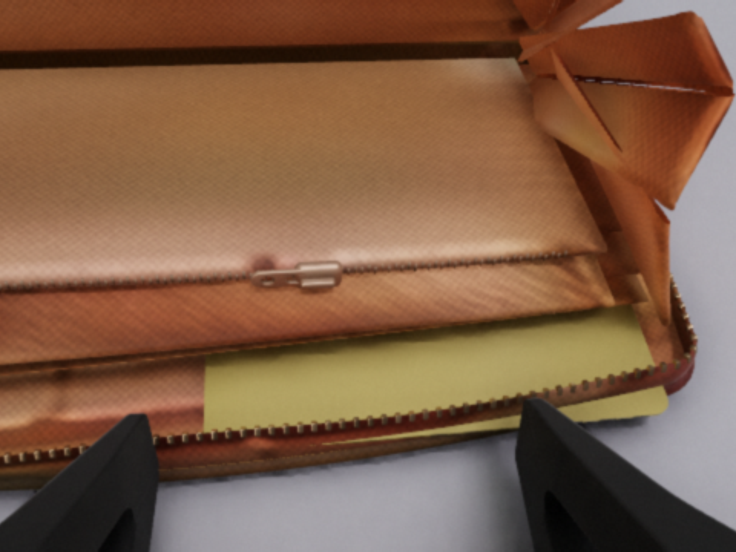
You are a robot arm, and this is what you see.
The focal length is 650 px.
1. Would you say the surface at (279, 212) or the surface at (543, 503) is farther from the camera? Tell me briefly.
My answer is the surface at (279, 212).
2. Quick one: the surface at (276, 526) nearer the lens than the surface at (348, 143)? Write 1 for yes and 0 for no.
1
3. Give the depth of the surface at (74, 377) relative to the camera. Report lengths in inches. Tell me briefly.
The surface at (74, 377) sits about 4.8 inches away.
